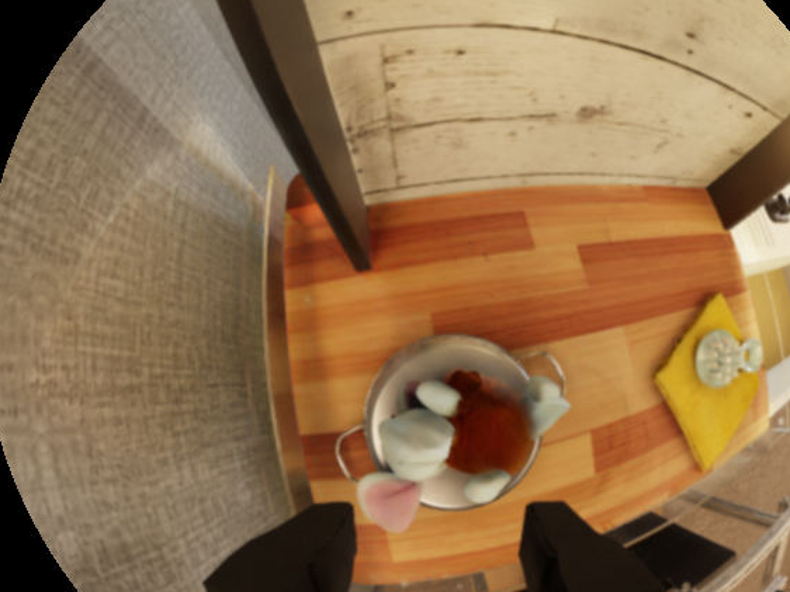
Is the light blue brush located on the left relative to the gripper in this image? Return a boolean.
False
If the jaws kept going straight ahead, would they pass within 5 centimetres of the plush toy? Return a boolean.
True
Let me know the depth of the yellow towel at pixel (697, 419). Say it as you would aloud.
Fifteen centimetres.
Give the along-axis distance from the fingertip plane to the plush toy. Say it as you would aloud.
Four centimetres.
